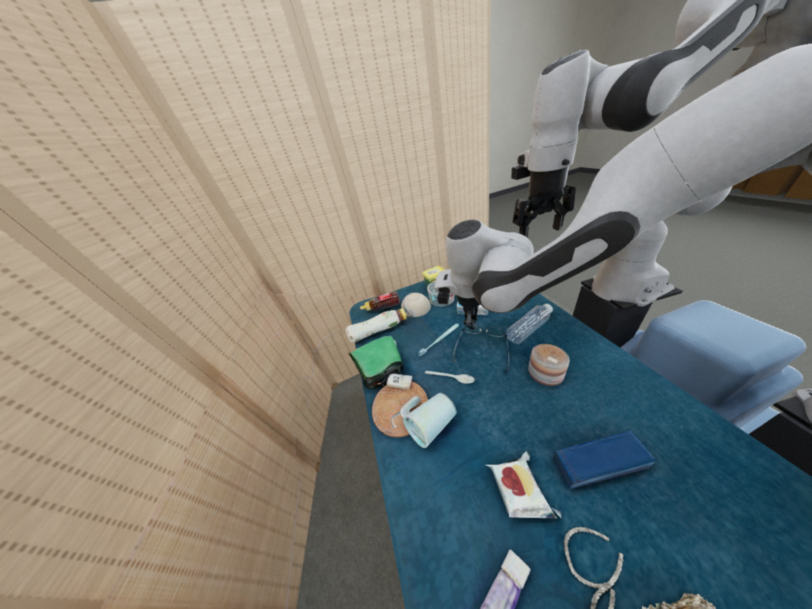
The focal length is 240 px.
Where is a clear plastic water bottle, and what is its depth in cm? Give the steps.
Pixel: (522, 324)
Endpoints: (509, 340), (547, 308)
Size in the image = √((547 - 509)² + (340 - 308)²) = 50 px
Actual size ≈ 15.8 cm
Depth = focal length · actual size / size in the image = 240 · 15.8 / 50 = 75.8 cm
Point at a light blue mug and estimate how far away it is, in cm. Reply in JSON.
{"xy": [423, 433], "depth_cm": 50.0}
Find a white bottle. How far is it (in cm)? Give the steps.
Pixel: (361, 333)
Endpoints: (347, 335), (400, 314)
Size in the image = √((400 - 347)² + (335 - 314)²) = 57 px
Actual size ≈ 20.0 cm
Depth = focal length · actual size / size in the image = 240 · 20.0 / 57 = 84.2 cm
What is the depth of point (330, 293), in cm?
131.2
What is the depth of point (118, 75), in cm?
67.2
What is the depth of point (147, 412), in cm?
58.1
